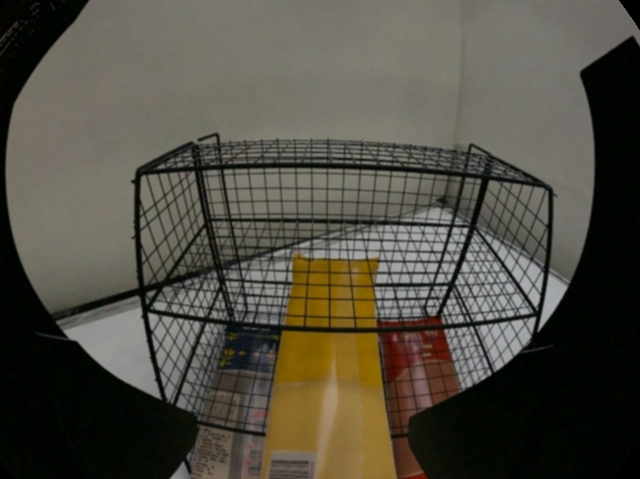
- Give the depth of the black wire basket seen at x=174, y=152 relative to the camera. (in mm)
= 163
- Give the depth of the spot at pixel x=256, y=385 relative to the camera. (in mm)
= 220
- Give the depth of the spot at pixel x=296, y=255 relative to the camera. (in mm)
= 272
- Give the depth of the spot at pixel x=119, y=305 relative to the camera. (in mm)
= 343
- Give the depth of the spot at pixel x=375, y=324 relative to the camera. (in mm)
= 194
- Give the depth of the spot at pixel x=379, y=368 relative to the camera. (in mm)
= 163
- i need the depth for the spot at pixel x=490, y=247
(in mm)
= 194
